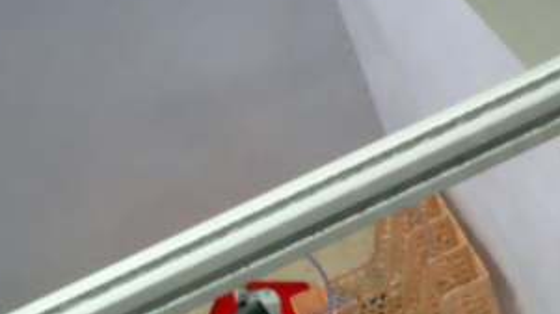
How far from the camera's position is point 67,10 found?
173.8cm

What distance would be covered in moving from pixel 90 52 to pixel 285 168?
46.6 centimetres

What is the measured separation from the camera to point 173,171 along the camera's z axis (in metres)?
1.972

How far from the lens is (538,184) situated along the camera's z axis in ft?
3.695

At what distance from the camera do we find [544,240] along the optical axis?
1.222 meters

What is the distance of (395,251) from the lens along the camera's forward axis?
1804 millimetres

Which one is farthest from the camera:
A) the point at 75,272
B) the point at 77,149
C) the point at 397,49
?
the point at 75,272

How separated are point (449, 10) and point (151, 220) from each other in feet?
3.342

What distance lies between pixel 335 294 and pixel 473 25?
1.022 m

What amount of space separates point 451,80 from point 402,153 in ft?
1.973

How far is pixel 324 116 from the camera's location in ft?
6.582

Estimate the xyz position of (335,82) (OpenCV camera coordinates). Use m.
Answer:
(0.109, -0.144, 1.971)

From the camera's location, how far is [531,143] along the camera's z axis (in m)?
0.735

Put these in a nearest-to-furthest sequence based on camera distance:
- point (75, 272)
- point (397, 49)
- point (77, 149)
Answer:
point (397, 49) < point (77, 149) < point (75, 272)

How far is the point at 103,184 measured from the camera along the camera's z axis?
1.941m

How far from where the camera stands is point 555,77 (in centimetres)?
74.3

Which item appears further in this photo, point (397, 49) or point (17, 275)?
point (17, 275)

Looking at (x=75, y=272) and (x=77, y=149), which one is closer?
(x=77, y=149)

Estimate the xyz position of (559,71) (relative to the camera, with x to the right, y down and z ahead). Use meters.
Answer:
(0.208, -0.064, 0.743)

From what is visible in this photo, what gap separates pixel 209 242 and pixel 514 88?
25.0cm

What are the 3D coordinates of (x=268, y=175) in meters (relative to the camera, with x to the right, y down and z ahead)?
(-0.022, 0.038, 2.044)

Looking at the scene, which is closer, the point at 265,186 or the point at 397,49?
the point at 397,49

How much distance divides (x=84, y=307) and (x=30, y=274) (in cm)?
133.5
